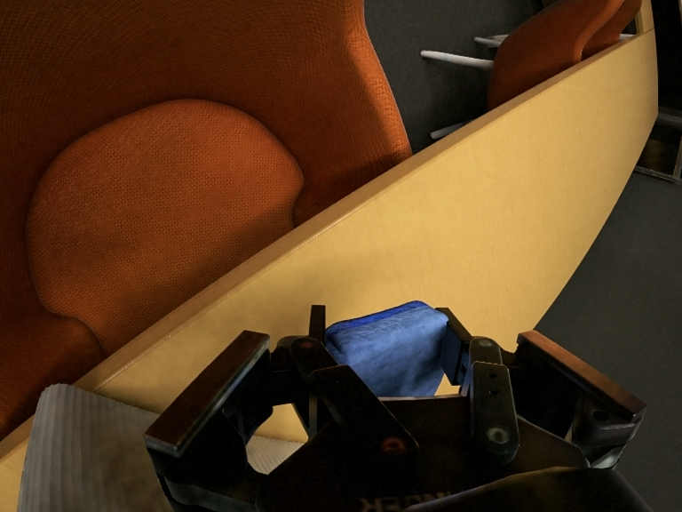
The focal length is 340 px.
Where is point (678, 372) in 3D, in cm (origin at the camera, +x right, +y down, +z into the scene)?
(67.2, 23.1, 42.3)

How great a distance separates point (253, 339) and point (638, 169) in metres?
1.49

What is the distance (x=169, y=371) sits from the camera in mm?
226

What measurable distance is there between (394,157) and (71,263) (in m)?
0.47

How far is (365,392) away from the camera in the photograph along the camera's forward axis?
3.36 inches

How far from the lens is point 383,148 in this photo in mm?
425

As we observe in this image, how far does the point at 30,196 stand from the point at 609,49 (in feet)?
3.92

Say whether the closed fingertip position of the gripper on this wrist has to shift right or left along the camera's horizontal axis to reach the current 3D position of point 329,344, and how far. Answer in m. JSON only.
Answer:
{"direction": "left", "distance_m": 0.024}

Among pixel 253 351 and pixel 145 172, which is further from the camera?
pixel 145 172

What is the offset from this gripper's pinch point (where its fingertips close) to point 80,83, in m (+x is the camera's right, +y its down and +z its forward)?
(-0.306, -0.223, 0.100)

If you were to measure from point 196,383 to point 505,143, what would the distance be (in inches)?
15.89

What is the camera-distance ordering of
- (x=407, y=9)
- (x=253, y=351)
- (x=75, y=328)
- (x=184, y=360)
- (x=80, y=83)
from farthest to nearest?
(x=407, y=9) → (x=75, y=328) → (x=80, y=83) → (x=184, y=360) → (x=253, y=351)

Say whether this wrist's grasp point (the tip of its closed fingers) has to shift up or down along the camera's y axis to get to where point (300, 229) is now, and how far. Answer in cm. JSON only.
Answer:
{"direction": "up", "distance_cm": 5.4}

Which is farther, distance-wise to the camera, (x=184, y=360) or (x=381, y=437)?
(x=184, y=360)

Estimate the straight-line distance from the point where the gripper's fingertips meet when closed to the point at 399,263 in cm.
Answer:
16.0

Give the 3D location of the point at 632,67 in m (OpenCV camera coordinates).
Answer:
(0.897, -0.581, 0.675)

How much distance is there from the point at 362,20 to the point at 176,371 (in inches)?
14.68

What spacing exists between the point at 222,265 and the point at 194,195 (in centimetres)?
11.9

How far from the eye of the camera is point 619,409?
71 mm

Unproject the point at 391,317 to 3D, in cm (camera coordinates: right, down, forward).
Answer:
(2.1, 2.6, 14.4)

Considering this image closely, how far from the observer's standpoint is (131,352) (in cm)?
21.5

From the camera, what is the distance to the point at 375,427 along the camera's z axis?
0.237 ft

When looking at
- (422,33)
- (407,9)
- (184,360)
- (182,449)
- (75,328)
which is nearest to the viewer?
(182,449)

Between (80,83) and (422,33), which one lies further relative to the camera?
(422,33)

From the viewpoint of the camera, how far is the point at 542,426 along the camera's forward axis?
0.333 ft

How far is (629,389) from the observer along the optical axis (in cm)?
46.1

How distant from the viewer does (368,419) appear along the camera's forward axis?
0.07 meters
